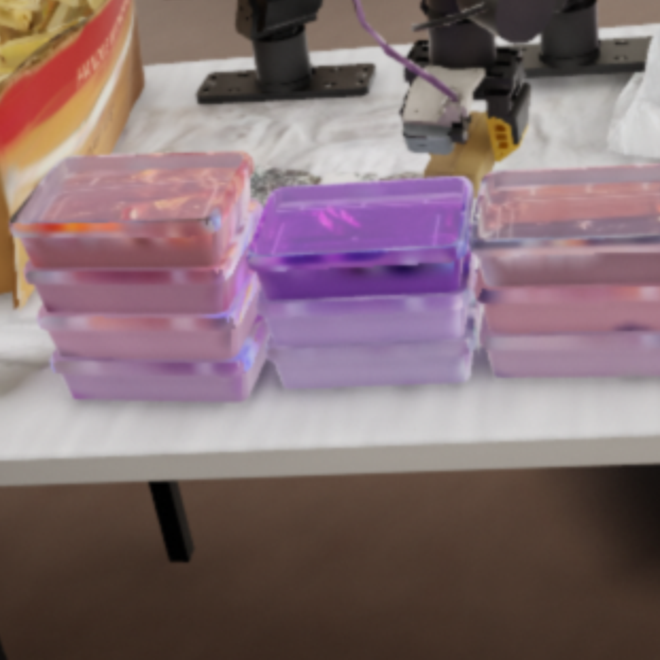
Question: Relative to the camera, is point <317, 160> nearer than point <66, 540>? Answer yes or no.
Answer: yes

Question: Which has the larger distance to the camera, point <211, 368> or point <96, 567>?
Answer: point <96, 567>

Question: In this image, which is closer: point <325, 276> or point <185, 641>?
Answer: point <325, 276>

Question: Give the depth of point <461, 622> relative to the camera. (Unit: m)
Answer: 1.87 metres

